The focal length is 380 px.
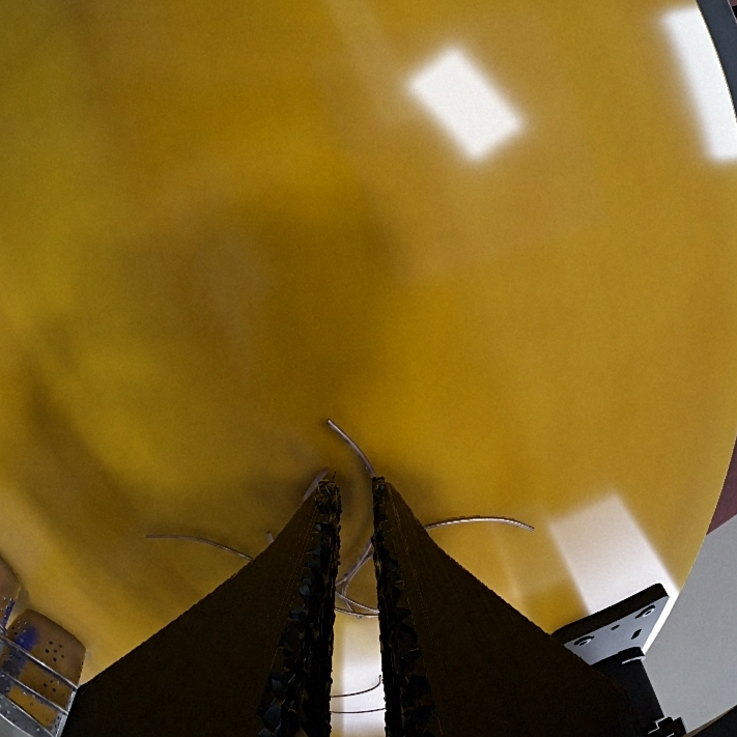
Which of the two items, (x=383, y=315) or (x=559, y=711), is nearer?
(x=559, y=711)

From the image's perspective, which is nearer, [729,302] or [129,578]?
[729,302]

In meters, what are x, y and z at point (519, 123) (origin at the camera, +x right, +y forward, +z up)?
(0.032, 0.065, 0.051)

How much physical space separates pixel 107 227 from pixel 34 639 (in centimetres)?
28.2

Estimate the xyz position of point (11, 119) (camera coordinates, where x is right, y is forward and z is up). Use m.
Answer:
(-0.096, 0.055, 0.067)

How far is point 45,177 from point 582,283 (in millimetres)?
136

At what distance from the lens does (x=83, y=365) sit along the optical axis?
86 millimetres

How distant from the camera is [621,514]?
0.11 metres

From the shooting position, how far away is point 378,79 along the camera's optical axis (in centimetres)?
6.1

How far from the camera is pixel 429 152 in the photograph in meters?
0.07

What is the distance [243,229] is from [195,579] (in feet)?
0.42

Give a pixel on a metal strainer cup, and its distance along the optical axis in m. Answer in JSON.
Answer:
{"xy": [53, 636], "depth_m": 0.155}

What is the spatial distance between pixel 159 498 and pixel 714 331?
182mm

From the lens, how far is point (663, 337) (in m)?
0.09

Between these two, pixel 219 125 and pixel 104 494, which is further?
pixel 104 494

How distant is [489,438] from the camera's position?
0.10m

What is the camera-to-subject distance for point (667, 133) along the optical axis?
0.204 ft

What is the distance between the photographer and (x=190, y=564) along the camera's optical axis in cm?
11.9
